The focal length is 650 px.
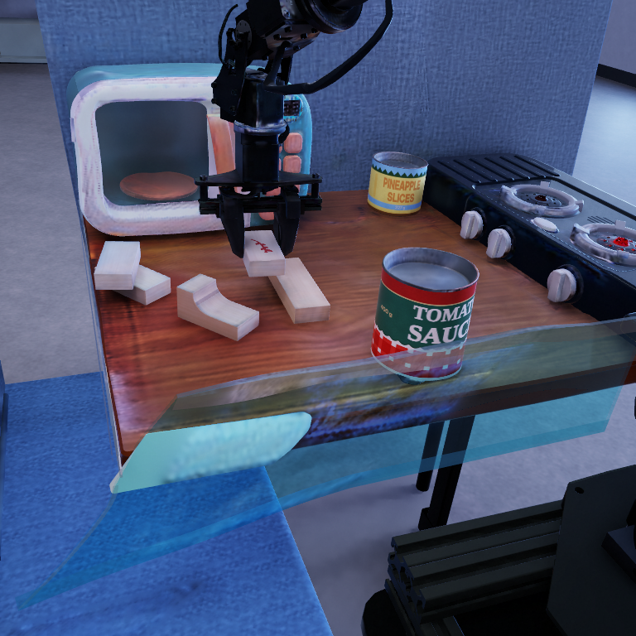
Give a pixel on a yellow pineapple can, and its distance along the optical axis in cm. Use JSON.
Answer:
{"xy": [402, 190], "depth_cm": 73.3}

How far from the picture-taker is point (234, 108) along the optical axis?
480 mm

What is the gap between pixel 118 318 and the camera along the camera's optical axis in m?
0.517

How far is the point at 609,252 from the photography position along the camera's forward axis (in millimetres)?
589

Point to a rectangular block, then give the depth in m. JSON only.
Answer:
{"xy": [259, 252], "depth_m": 0.525}

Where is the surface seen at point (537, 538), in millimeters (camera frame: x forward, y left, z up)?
(351, -119, -120)

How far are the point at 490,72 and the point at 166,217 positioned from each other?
447mm

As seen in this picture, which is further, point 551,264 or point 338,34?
point 338,34

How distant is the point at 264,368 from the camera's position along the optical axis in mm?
476

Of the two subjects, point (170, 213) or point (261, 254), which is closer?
point (261, 254)

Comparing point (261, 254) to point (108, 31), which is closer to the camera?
point (261, 254)

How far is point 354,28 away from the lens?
0.715 m

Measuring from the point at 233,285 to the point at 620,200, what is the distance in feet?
1.492

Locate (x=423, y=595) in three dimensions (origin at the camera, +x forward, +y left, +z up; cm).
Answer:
(31.5, -5.1, -13.5)

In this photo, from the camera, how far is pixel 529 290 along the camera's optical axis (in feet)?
2.025

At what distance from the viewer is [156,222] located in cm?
63.4

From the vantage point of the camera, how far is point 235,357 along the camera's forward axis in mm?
484

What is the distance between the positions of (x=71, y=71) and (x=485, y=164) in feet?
1.583

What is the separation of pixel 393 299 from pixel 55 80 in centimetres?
42.3
